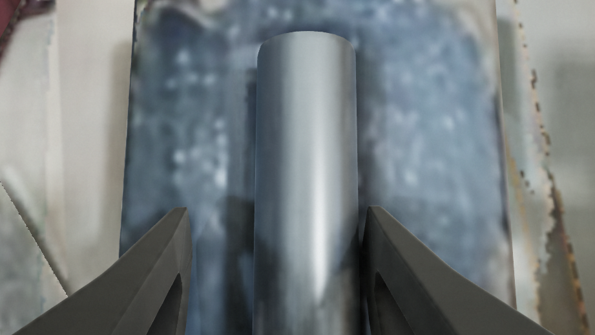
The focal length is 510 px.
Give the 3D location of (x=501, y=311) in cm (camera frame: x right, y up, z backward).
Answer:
(2.8, -2.0, -7.1)

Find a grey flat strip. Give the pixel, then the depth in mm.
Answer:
[24,275], 162 mm

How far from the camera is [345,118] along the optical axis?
0.358 ft

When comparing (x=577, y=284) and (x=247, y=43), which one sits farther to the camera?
(x=577, y=284)

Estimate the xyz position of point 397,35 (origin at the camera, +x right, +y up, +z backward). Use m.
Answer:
(0.027, 0.035, -0.136)

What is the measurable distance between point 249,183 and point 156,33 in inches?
1.86

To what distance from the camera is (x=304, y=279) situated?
0.100 m

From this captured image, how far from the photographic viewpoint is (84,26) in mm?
179

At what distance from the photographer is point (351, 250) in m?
0.105

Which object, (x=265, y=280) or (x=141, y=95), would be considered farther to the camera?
(x=141, y=95)

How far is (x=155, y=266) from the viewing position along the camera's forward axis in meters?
0.084

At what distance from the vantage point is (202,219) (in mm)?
126

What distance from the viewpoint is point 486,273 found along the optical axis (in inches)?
4.99

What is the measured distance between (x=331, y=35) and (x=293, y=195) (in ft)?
0.117

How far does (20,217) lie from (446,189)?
5.26 inches

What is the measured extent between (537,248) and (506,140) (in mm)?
37

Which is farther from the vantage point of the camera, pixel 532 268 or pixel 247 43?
pixel 532 268

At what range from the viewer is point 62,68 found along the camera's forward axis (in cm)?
17.7
